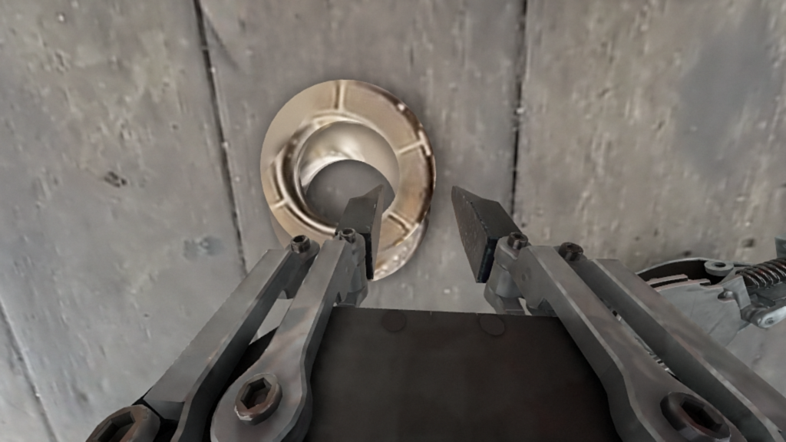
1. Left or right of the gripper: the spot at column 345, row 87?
Left.
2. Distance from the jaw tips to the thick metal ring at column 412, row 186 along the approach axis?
0.8 centimetres.
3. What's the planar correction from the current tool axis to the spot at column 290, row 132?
7.3 centimetres left, 2.7 centimetres up.
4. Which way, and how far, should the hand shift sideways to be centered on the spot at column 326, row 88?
5.1 centimetres left.
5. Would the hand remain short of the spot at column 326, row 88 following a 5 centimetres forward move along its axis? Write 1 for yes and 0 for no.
0
